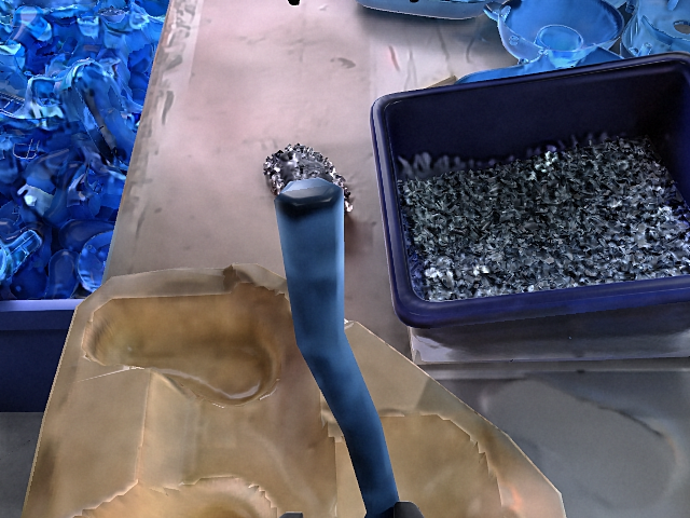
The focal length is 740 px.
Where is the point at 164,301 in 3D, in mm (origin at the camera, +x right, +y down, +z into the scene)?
(-77, 18, 315)

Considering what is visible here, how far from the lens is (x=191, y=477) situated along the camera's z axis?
10.96 inches

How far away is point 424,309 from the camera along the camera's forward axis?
0.29 metres

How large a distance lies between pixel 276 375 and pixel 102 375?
7.0cm

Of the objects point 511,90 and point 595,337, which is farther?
point 511,90

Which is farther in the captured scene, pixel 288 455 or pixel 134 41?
pixel 134 41

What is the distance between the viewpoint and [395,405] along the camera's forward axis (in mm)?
273

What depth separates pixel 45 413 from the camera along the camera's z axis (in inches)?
11.00

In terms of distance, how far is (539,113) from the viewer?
0.38 metres

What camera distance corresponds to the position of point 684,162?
0.36 meters

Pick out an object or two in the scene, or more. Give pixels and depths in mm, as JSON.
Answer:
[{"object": "blue lever", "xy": [304, 253], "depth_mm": 71}]

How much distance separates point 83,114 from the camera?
0.73 m

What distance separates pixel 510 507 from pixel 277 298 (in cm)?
12.5

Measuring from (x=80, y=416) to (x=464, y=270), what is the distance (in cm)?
18.3

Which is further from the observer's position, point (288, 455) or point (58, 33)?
point (58, 33)

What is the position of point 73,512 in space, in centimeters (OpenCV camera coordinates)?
(-9.4, 8.7, 25.5)

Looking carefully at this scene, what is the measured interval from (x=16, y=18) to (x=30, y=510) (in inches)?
25.53

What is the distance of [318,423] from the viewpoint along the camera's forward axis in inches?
10.74
